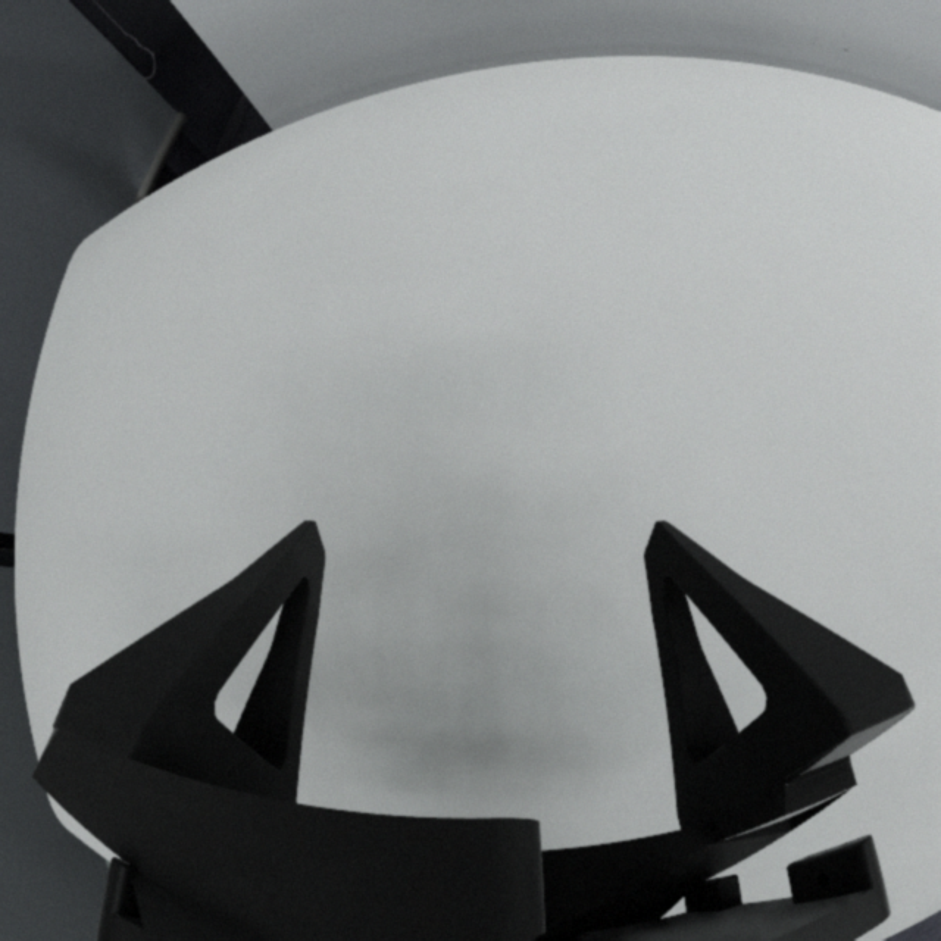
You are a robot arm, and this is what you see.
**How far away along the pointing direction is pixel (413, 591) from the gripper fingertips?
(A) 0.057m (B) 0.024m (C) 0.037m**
A

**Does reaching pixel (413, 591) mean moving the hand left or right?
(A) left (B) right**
A

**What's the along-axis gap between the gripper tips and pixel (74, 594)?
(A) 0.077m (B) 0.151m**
A

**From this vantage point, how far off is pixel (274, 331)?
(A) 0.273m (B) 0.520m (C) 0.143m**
A

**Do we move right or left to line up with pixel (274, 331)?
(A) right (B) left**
B

